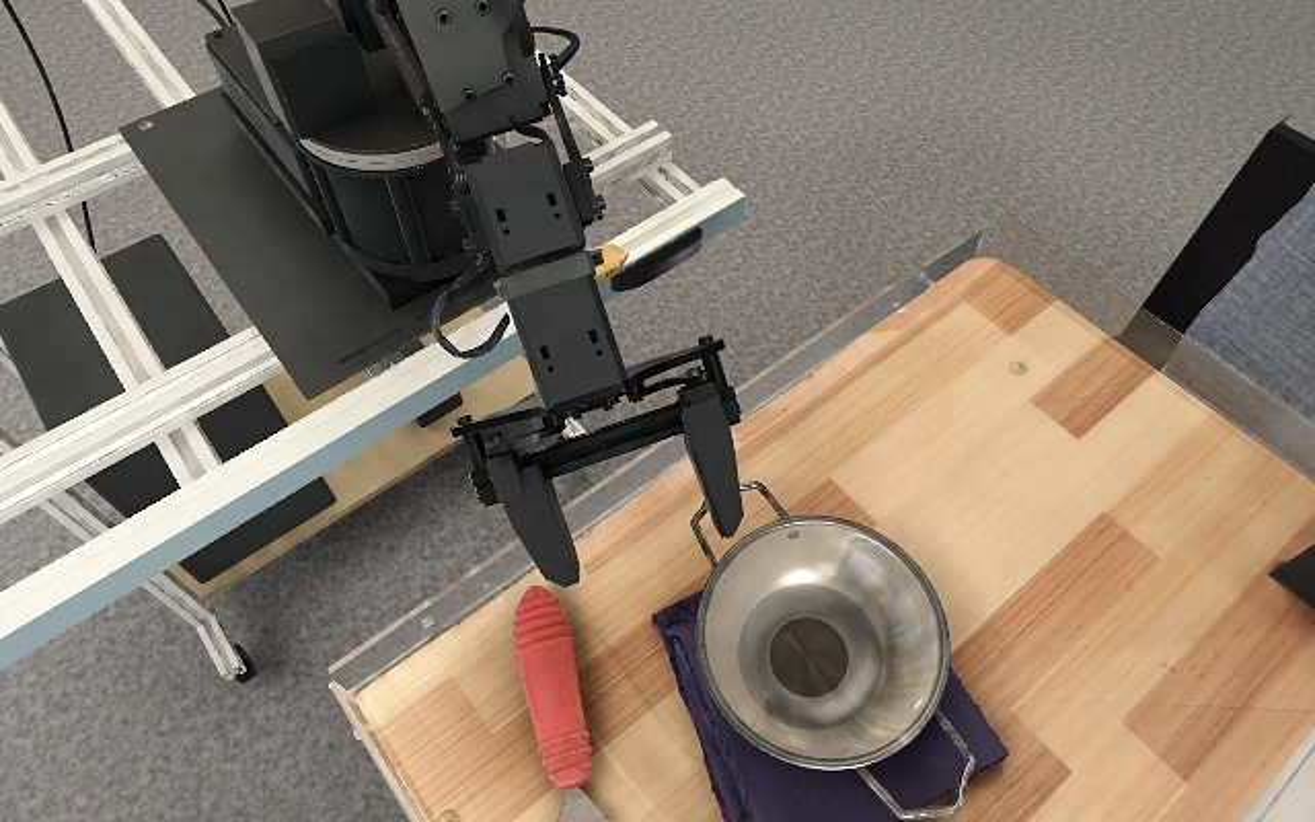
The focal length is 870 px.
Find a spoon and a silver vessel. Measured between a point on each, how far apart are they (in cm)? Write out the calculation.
Spoon: pixel (553, 693), depth ≈ 33.4 cm
Silver vessel: pixel (822, 681), depth ≈ 34.6 cm
Gap across the image ≈ 10.6 cm
Depth gap = 34.6 - 33.4 = 1.2 cm
Total distance = √(gap across the image² + depth gap²) = √(10.6² + 1.2²) = 10.7 cm
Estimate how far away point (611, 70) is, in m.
1.542
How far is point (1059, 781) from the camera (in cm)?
33.4
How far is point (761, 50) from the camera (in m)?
1.577
